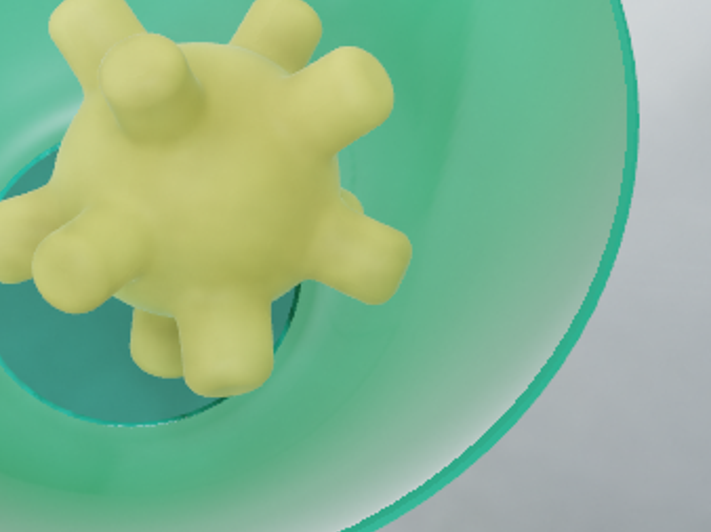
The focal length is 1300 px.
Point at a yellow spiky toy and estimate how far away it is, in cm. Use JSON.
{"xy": [198, 196], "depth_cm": 20.4}
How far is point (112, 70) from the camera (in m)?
0.20
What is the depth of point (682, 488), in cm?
24.4
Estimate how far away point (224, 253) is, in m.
0.21
